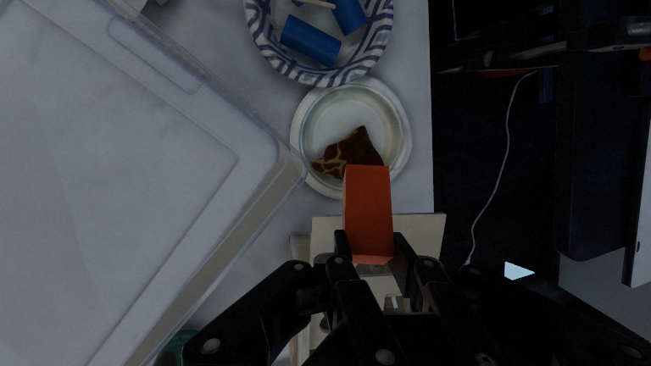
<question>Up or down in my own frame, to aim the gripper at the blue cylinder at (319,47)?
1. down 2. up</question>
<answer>2. up</answer>
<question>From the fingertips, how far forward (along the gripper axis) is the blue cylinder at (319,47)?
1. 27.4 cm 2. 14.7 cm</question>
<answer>2. 14.7 cm</answer>
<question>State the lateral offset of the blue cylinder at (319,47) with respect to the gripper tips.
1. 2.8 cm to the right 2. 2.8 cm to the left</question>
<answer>2. 2.8 cm to the left</answer>
